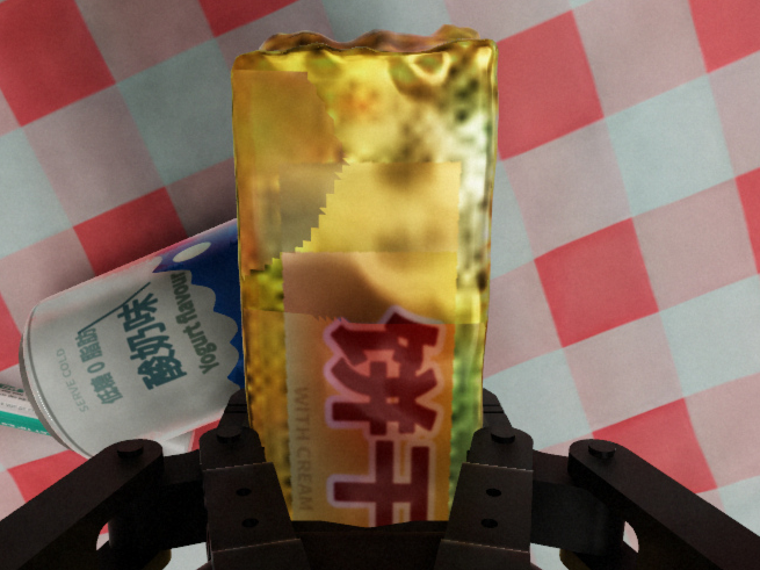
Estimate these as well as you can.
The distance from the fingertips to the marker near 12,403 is 0.17 meters.
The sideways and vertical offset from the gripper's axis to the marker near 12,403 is 0.14 meters left and 0.04 meters down.
